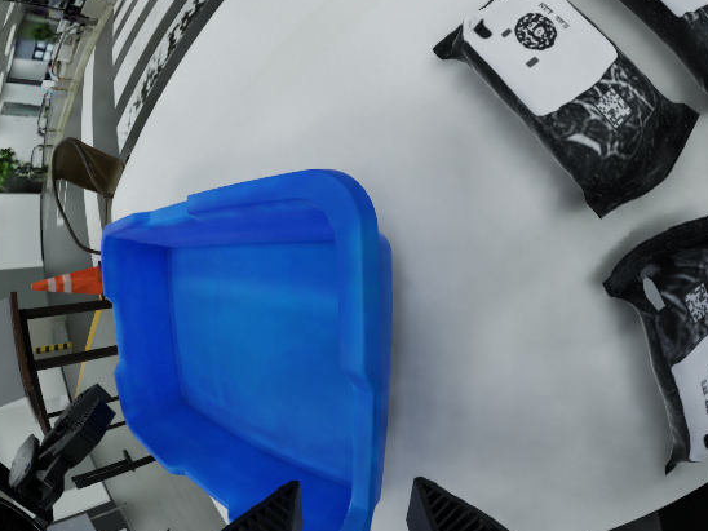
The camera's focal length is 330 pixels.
**Question:** Looking at this photo, what's the depth of the point at (419, 393)?
**Answer:** 18.5 centimeters

**Question:** Report the depth value at the black packet at (671, 275).
**Answer:** 9.2 centimeters

**Question:** How much extra depth does the brown chair at (79, 169) have over the blue bin at (225, 282)?
**Answer:** 93.8 centimeters

**Question:** How far does the camera sit from the point at (474, 296)?
**Answer:** 16.6 centimeters

**Question:** What's nearer the camera in this picture, the point at (650, 313) or the point at (603, 494)?
**Answer:** the point at (650, 313)

